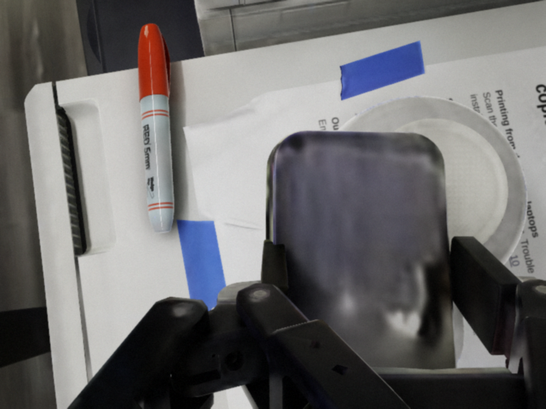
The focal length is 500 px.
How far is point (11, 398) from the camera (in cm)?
123.7
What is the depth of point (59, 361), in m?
0.319
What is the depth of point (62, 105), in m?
0.336
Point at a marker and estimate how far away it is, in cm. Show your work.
Pixel: (156, 133)
Endpoints: (153, 94), (162, 232)
Span in the image = sqrt((162 - 153)^2 + (232 - 94)^2) = 138 px
Actual span ≈ 8.8 cm
Distance from the camera = focal length * actual span / span in the image = 500 * 8.8 / 138 = 31.9 cm
